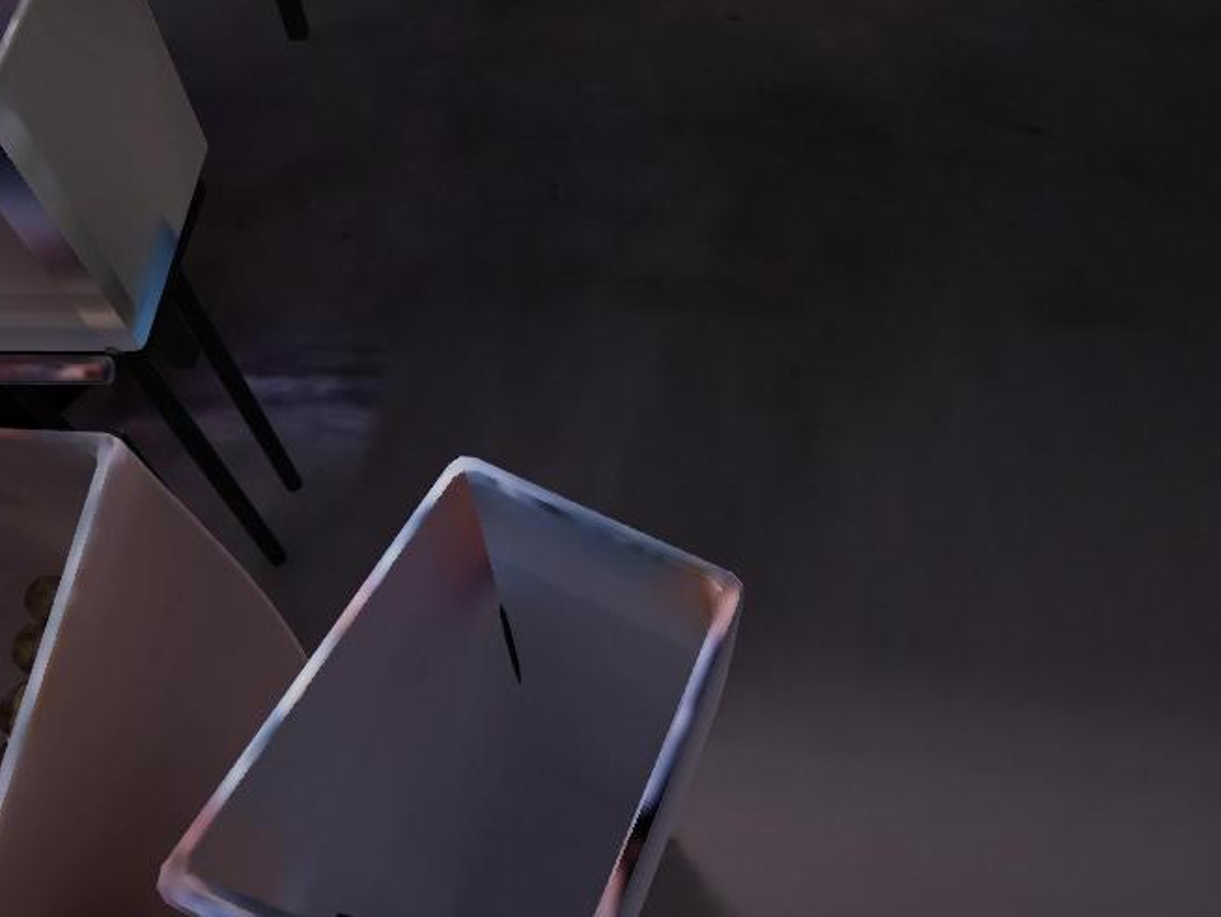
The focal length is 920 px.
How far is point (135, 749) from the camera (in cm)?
57.0
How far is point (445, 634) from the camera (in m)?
0.639
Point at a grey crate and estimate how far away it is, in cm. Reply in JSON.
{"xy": [512, 620], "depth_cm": 74.7}
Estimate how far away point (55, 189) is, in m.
0.605
